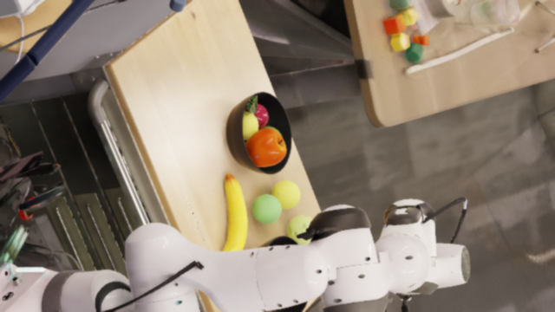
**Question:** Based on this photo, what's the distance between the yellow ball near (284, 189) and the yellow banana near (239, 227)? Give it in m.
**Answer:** 0.17 m

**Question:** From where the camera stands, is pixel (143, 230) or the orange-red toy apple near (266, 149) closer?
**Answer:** pixel (143, 230)

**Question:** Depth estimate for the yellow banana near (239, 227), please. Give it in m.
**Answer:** 4.16 m

